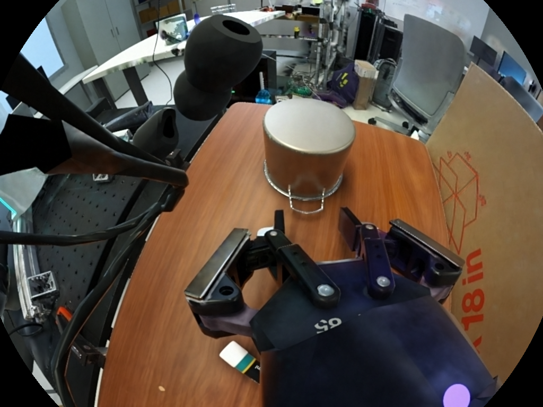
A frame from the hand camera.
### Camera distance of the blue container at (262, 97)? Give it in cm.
I'd say 135.5 centimetres.

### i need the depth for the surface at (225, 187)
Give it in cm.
Estimated at 22.5 centimetres.

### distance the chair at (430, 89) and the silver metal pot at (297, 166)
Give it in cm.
Around 118.9 centimetres, point to point.

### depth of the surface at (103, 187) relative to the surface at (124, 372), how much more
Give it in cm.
The gap is 13.1 centimetres.

